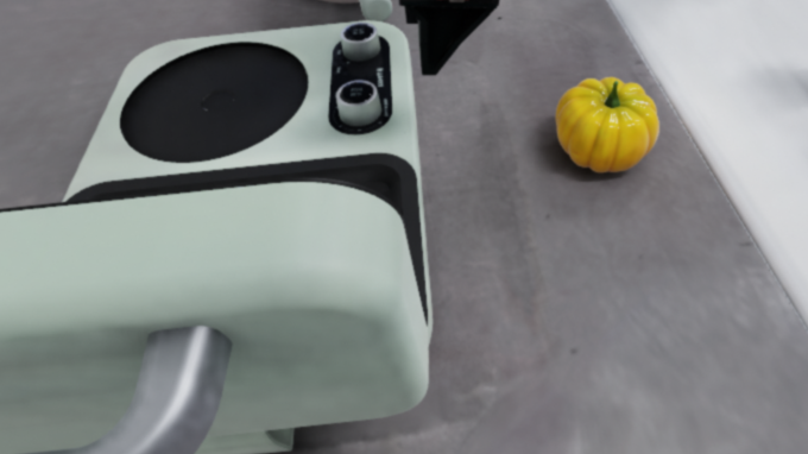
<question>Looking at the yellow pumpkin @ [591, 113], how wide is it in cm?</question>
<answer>7.9 centimeters</answer>
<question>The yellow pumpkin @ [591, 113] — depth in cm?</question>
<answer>46.1 centimeters</answer>
